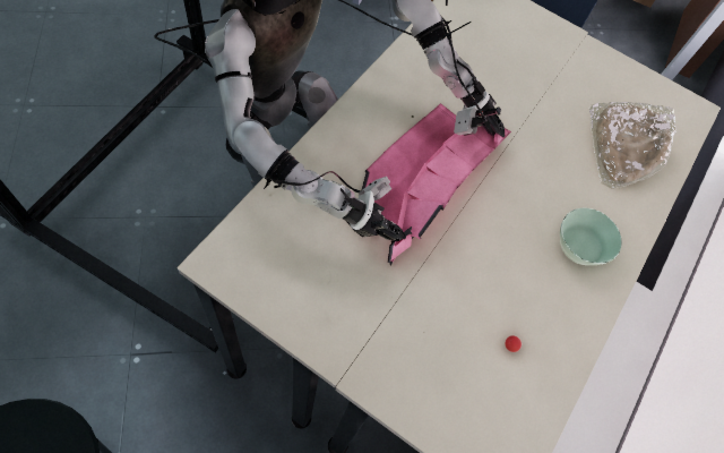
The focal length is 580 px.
[INFO] the clear plastic package at (x=628, y=159) range from camera: 1.4 m
[INFO] the spot at pixel (x=148, y=2) to the spot at pixel (x=436, y=412) depth separation: 1.4 m
[INFO] distance the spot at pixel (x=436, y=412) to the green bowl at (x=598, y=244): 0.5 m
[INFO] the green bowl at (x=598, y=244) vs the spot at pixel (x=97, y=42) farther: the spot at pixel (x=97, y=42)
[INFO] d(the clear plastic package at (x=628, y=159), the spot at pixel (x=190, y=129)): 1.6 m
[INFO] the spot at pixel (x=62, y=443) z distance from camera: 1.3 m
[INFO] less depth (the spot at pixel (x=190, y=129) vs the spot at pixel (x=402, y=314)): the spot at pixel (x=402, y=314)
[INFO] d(the spot at pixel (x=148, y=2), the spot at pixel (x=192, y=2)): 0.6 m
